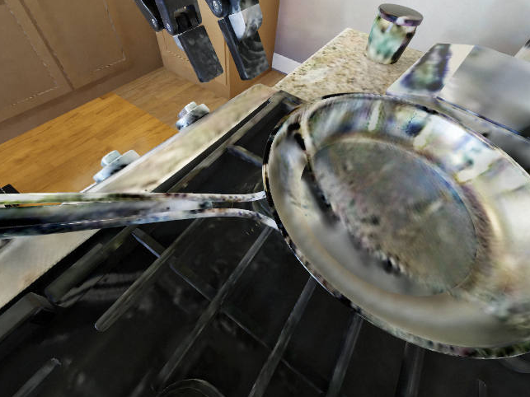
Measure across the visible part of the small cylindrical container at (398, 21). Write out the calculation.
Real span ≈ 8.2 cm
Edge pixels: (371, 27), (410, 40)
Span in the image = sqrt((410 - 371)^2 + (40 - 27)^2) = 41 px
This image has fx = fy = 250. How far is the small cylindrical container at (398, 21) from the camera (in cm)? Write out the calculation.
Distance from the camera = focal length * real span / span in the image = 250 * 8.2 / 41 = 50.0 cm
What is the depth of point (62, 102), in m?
1.61
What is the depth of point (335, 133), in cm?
32.4
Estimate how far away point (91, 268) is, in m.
0.21
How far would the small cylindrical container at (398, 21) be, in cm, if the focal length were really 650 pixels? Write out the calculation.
Distance from the camera = focal length * real span / span in the image = 650 * 8.2 / 41 = 130.0 cm
